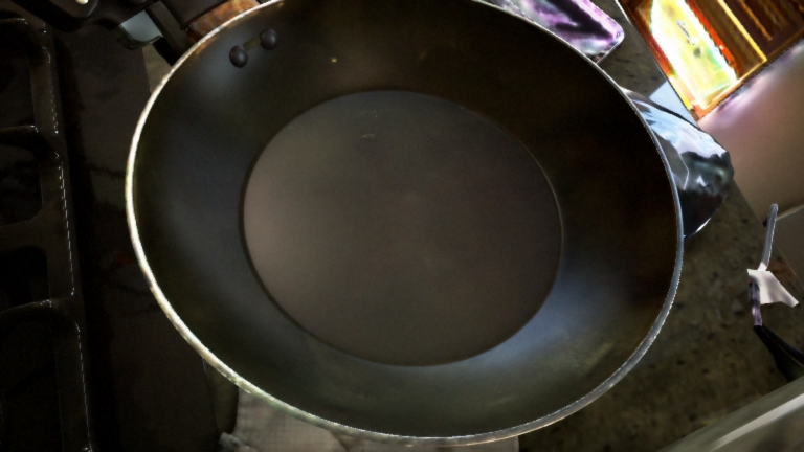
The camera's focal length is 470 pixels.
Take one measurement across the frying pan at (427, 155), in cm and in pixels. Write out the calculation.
Physical span ≈ 19.6 cm
Edge pixels: (127, 223), (682, 223)
Span in the image = 682 - 127 = 555 px
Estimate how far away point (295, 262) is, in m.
0.186
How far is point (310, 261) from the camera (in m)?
0.187
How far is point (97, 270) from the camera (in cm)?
34.6
